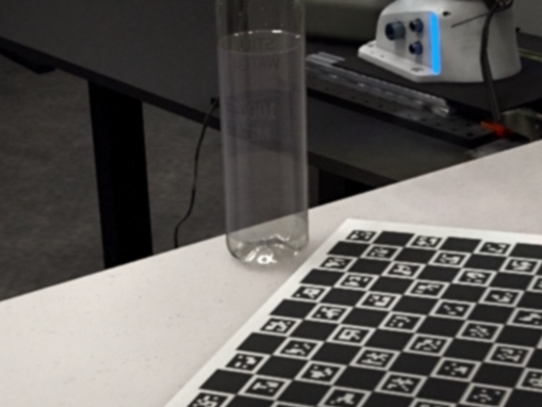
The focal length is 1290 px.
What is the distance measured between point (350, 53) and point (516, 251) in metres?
0.88

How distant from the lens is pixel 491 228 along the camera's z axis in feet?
3.83

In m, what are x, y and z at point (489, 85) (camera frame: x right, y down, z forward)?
(0.259, -0.139, 1.543)

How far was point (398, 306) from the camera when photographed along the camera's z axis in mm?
1002

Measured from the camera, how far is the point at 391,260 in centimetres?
108.5

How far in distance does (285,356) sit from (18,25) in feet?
4.34

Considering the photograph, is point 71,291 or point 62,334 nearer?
point 62,334

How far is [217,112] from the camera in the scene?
5.522ft

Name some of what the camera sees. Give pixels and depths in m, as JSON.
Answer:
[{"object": "checkerboard calibration board", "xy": [330, 385], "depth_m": 0.895}, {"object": "water bottle", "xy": [259, 90], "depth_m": 1.035}]

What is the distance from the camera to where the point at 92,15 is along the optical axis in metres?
2.17

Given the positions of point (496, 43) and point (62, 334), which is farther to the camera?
point (496, 43)

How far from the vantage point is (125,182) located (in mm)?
2476

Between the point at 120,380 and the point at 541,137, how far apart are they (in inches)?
28.85

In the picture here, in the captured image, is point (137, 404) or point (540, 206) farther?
point (540, 206)

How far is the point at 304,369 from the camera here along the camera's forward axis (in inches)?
36.22

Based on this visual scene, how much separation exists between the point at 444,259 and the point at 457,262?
0.042ft

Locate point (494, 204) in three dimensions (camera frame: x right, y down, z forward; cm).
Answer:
(21.1, 0.1, 122.0)

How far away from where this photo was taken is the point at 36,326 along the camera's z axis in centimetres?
101.5
